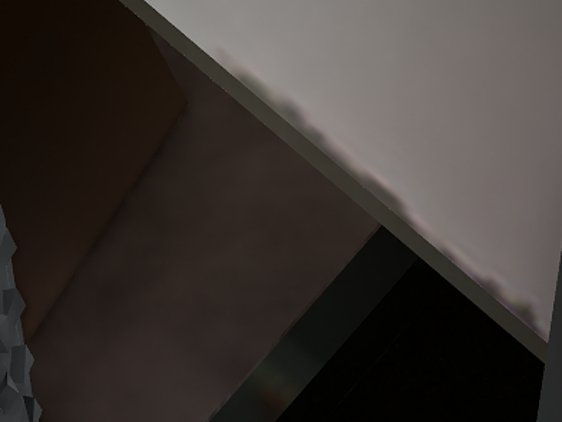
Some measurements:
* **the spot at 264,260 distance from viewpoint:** 85.6cm
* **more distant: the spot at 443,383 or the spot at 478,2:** the spot at 443,383
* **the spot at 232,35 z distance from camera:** 11.0cm
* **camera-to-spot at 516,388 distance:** 42.2cm
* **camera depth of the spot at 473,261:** 10.7cm
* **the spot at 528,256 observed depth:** 10.8cm
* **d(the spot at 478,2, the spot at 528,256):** 3.5cm
